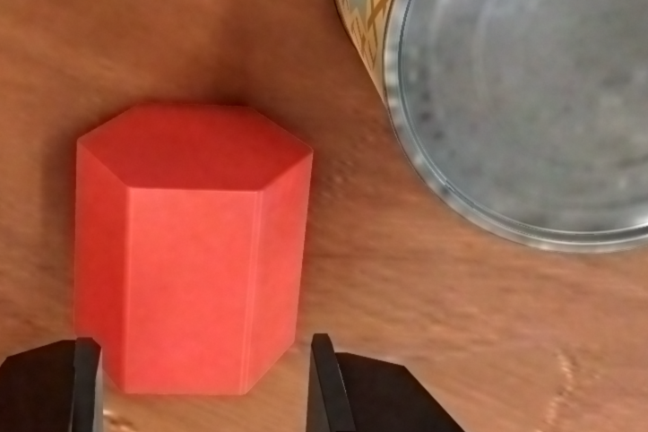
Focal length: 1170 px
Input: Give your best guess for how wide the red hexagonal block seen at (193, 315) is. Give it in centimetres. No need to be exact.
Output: 4 centimetres
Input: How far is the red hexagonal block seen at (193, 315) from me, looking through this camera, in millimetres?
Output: 197 millimetres
